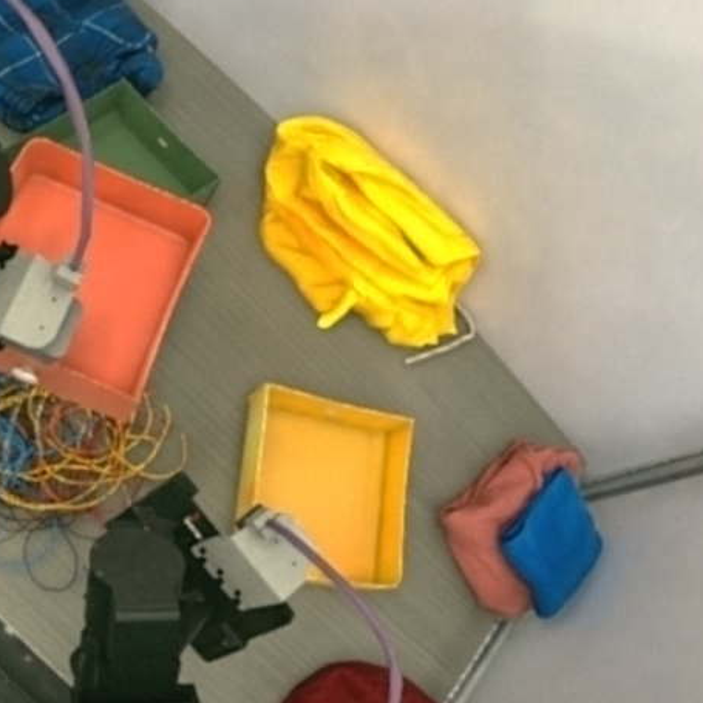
est. distance the pink folded cloth at 518,465 to the blue folded cloth at 539,535: 0.107 metres
the pink folded cloth at 518,465 depth: 0.873 metres
camera depth of point 217,229: 0.840 metres
3D dist the yellow crumpled cloth at 317,235 to point 541,215: 0.280 metres
more distant: point 210,618 or the yellow crumpled cloth at 317,235: The yellow crumpled cloth at 317,235
measured depth of the blue folded cloth at 539,535: 0.799 metres
true distance point 210,618 to point 459,206: 0.609 metres
distance from point 217,229 to point 631,138: 0.505 metres
